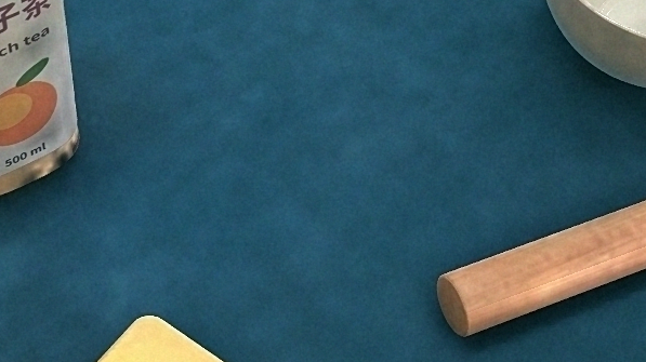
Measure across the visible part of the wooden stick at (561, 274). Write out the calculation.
Physical span ~ 2.5 cm
Edge pixels: (547, 236), (569, 297)
Span in pixels = sqrt((569 - 547)**2 + (297 - 236)**2) = 65 px
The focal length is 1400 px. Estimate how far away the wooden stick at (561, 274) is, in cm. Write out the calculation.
Distance = focal length * physical span / span in pixels = 1400 * 2.5 / 65 = 53.8 cm
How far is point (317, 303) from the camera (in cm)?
54.6
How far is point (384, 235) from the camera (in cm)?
56.4
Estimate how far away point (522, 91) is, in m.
0.60
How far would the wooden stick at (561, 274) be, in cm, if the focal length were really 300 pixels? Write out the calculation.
Distance = focal length * physical span / span in pixels = 300 * 2.5 / 65 = 11.5 cm
